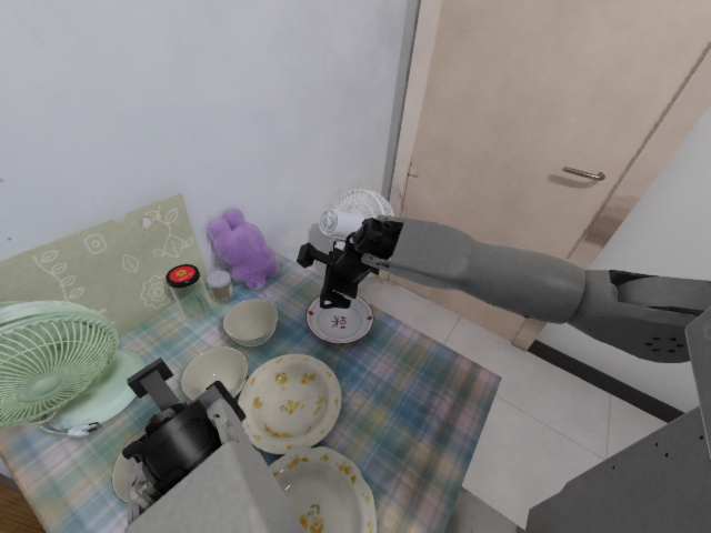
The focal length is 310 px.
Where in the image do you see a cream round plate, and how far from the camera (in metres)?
(296, 419), 0.659 metres

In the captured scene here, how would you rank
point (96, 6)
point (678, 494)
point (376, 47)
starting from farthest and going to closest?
point (376, 47) → point (96, 6) → point (678, 494)

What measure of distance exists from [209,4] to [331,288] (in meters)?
0.64

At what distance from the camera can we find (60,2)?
48.4 cm

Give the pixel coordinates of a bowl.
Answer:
(242, 325)

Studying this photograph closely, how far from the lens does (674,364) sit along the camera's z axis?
134.3 cm

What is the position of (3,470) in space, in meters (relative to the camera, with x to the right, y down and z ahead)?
(-0.788, 0.457, 0.702)

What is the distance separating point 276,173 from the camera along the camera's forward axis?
101.8 centimetres

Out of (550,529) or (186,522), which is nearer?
(186,522)

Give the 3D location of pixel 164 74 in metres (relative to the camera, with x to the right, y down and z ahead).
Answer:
(-0.389, -0.392, 0.640)

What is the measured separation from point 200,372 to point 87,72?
1.972 feet

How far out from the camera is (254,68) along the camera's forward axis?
2.626ft

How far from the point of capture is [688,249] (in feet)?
3.68

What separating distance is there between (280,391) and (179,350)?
0.928 feet

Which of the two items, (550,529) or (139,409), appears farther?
(139,409)

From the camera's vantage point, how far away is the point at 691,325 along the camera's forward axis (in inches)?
10.76

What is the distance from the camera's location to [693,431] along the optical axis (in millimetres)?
302

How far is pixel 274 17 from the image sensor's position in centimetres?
78.8

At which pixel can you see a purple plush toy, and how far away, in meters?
[236, 244], 0.873 meters

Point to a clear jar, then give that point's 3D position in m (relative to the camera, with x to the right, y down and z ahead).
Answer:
[190, 298], at (-0.409, 0.079, 0.777)

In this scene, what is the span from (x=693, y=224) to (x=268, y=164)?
4.757ft
